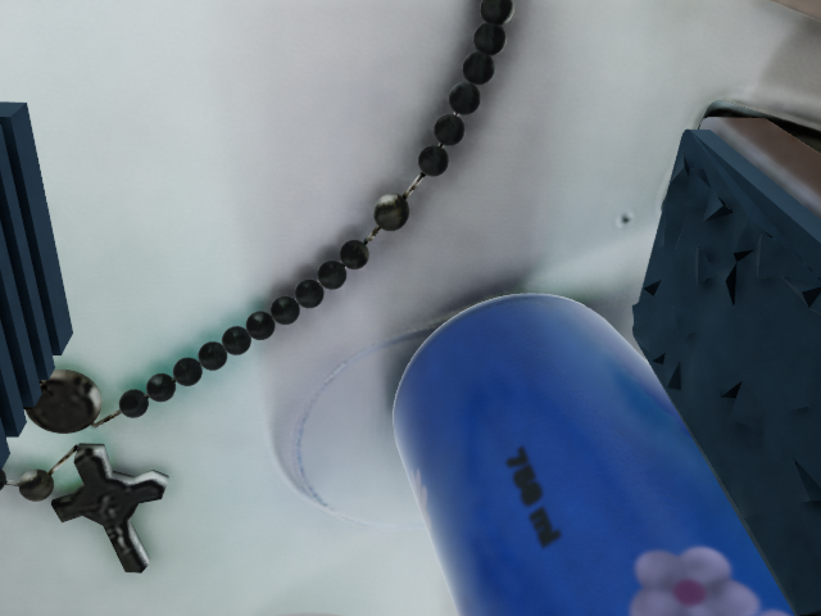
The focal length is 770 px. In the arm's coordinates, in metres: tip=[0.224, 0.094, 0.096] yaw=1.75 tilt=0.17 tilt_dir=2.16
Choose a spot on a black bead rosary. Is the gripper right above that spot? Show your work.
Black bead rosary: at (75, 399)
Spot straight below the gripper: (263, 40)
Error right in the picture: about -0.052 m
Error up in the picture: about -0.088 m
Picture right, in the arm's axes = (cos(yaw), sin(yaw)) = (cos(1.75), sin(1.75)) = (-0.178, 0.984)
Picture up, in the arm's axes = (-sin(yaw), cos(yaw)) = (-0.984, -0.178)
Move = error right * picture right + error up * picture up = -0.052 * (-0.178, 0.984) + (-0.088) * (-0.984, -0.178) = (0.096, -0.036) m
Goal = tip + move = (0.224, 0.094) + (0.096, -0.036) = (0.320, 0.058) m
Distance to move = sqrt(0.096^2 + (-0.036)^2) = 0.103 m
Lined up (within 0.02 m)? 0.103 >= 0.02, so no
